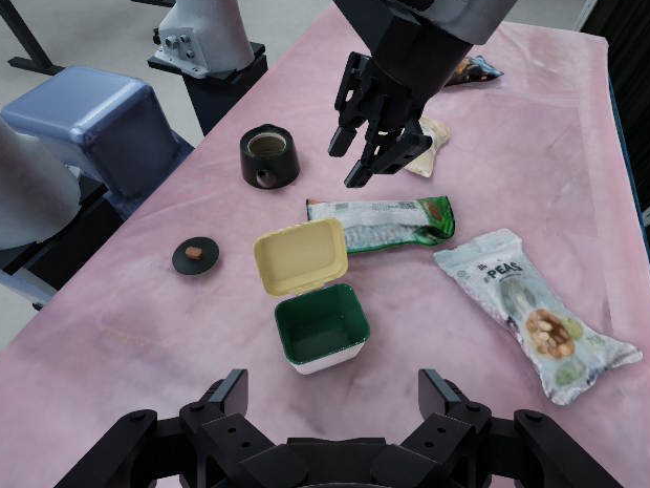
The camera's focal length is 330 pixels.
What distance is the black round container at column 274, row 170 from the camera at?
0.491 m.
What distance is the yellow-lidded box at column 319, row 321 from the camera at?
0.389 m.
What's the camera's distance to the spot at column 214, row 59?
0.683 m.
what's the real distance the black round container at column 274, row 170 to the yellow-lidded box at column 319, row 321
0.236 m.
